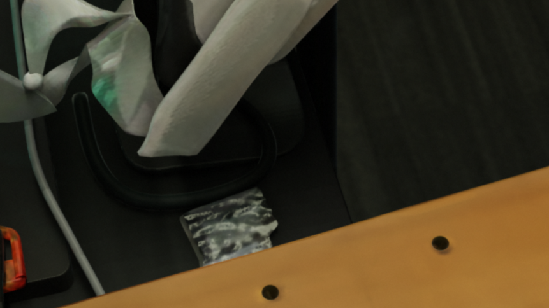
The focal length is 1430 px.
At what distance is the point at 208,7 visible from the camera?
26.15 inches

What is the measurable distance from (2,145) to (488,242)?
0.30 meters

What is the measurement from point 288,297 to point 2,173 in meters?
0.23

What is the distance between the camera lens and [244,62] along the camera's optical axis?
671 millimetres

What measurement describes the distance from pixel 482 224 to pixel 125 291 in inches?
6.46

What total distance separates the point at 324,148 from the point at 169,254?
0.362ft

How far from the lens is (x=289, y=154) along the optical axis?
2.656 ft

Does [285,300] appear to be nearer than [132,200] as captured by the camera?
Yes

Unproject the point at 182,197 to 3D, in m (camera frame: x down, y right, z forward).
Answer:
(0.024, -0.050, 0.784)

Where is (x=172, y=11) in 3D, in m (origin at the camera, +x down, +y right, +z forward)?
(-0.068, -0.048, 0.676)

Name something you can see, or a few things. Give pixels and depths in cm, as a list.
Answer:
- white vr headset [213, 53]: 66.5 cm

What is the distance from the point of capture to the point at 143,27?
0.67 metres

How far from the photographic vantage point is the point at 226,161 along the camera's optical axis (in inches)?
31.60

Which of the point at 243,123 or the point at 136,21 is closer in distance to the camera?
the point at 136,21

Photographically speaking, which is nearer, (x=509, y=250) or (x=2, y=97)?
(x=509, y=250)

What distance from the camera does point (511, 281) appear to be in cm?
63.1

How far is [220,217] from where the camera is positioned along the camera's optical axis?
77.7 centimetres

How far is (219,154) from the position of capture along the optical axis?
80.5 centimetres
